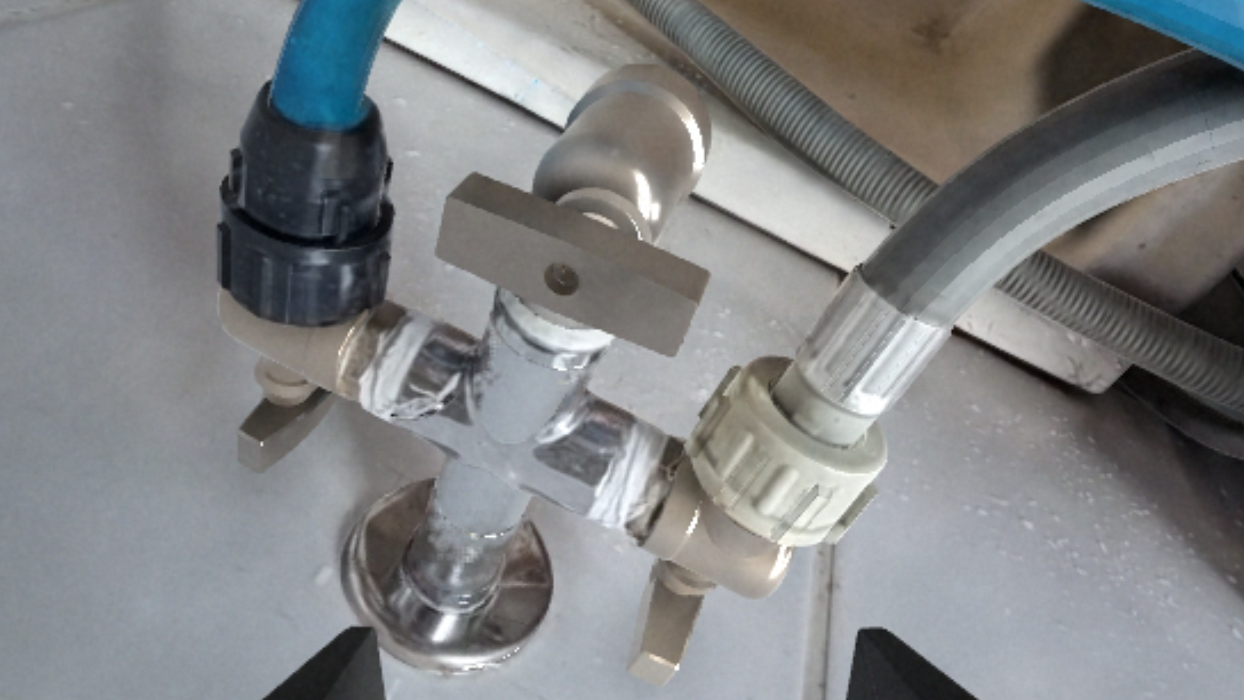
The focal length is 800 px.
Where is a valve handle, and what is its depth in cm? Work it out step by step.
Location: (680, 611)
Edge pixels: (644, 681), (674, 592)
Size in the image = √((674 − 644)² + (681 − 592)²) = 94 px
Real size ≈ 2.0 cm
Distance from the camera = focal length × real size / size in the image = 800 × 2.0 / 94 = 17.0 cm
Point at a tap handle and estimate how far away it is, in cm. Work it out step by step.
Location: (497, 245)
Edge pixels: (443, 209), (695, 317)
Size in the image = √((695 − 443)² + (317 − 209)²) = 274 px
Real size ≈ 3.8 cm
Distance from the camera = focal length × real size / size in the image = 800 × 3.8 / 274 = 11.1 cm
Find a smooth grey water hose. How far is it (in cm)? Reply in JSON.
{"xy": [1082, 156], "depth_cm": 11.3}
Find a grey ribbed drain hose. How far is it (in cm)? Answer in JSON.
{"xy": [810, 124], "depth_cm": 38.7}
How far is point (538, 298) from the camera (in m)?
0.11
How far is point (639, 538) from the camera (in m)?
0.16
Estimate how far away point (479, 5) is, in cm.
39.6
